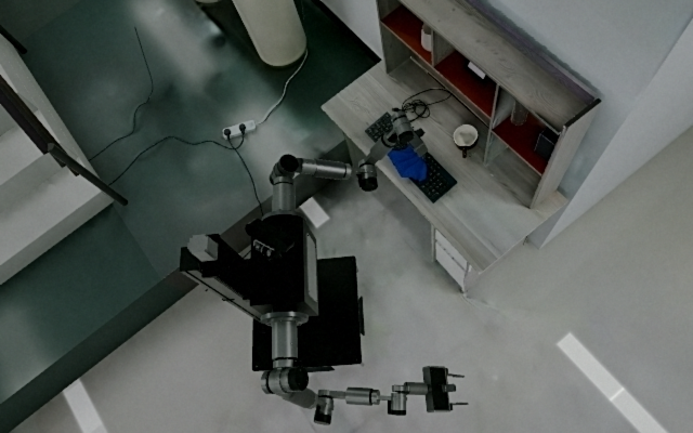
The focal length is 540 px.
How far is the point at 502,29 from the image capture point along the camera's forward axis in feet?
5.620

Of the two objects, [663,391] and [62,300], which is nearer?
[663,391]

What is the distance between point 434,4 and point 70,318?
224.7 centimetres

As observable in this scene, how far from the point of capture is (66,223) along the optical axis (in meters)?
2.806

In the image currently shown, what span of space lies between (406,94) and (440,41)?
0.496m

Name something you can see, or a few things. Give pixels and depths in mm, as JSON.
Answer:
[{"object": "black keyboard", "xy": [433, 191], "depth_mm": 2171}, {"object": "dark brown mug", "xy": [468, 133], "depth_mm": 2252}, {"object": "white power strip", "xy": [226, 131], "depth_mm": 2915}]

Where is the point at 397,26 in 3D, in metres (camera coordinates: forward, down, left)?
(2.097, -0.738, -0.200)

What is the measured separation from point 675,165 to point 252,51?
7.848 feet

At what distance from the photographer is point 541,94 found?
1.648m

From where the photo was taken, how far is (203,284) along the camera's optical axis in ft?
6.042

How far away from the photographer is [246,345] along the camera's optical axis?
281.1 centimetres

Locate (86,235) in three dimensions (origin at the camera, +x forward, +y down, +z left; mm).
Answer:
(2859, 100, 1379)

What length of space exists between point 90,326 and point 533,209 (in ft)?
7.033

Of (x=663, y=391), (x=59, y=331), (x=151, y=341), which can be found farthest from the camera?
(x=151, y=341)

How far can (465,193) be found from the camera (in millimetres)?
2169

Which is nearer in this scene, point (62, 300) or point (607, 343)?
point (607, 343)

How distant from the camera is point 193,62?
10.458 feet

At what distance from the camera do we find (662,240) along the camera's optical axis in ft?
8.832
